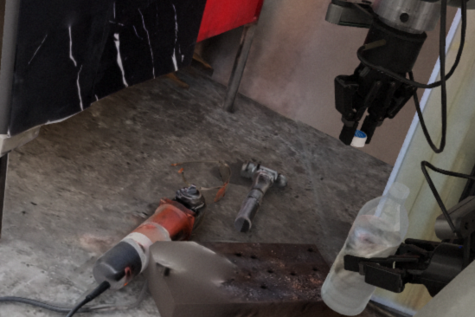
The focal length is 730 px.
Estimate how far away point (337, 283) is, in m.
1.053
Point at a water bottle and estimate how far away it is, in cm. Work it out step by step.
Location: (346, 289)
Opposite edges: (337, 312), (402, 183)
Size in the image = √((402 - 337)² + (312 - 183)²) = 144 px
Physical size ≈ 21.2 cm
Distance = focal length · physical size / size in the image = 730 · 21.2 / 144 = 107.5 cm
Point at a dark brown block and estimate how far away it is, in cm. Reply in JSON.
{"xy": [233, 288], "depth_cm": 112.7}
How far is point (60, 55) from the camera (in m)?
1.050
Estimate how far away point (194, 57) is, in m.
1.803
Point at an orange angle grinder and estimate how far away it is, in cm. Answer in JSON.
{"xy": [167, 220], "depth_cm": 121.6}
